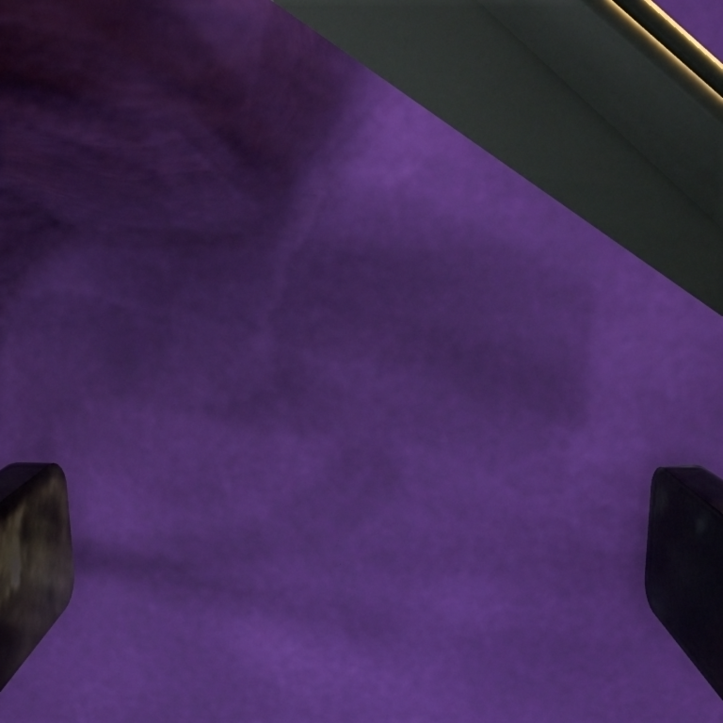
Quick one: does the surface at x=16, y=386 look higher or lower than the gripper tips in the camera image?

The surface at x=16, y=386 is higher in the camera image.

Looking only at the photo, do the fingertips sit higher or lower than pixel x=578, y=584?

In the photo, the fingertips appear higher than pixel x=578, y=584.

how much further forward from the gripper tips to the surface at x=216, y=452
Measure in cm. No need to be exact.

Close to 1 centimeter.

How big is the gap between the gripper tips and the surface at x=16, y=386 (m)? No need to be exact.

0.06 meters from the fingertips.

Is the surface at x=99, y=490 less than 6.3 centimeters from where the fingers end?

yes

